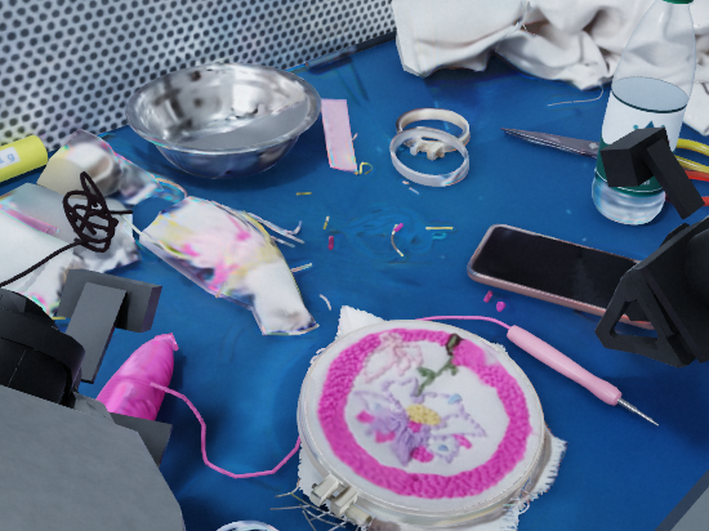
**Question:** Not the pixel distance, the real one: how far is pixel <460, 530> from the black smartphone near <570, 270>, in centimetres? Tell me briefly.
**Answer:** About 27.0 centimetres apart.

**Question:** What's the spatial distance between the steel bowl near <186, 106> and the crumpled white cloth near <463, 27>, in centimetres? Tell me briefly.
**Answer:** About 33.0 centimetres, straight-line.

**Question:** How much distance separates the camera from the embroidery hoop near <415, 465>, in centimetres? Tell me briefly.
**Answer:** About 61.2 centimetres from the camera.

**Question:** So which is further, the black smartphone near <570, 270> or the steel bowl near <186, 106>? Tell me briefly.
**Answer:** the steel bowl

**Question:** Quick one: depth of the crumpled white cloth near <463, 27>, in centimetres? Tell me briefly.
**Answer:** Roughly 107.2 centimetres from the viewpoint.

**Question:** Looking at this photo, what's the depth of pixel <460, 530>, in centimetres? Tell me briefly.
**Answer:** That's 58.8 centimetres.

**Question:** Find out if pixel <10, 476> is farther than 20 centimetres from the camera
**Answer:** yes

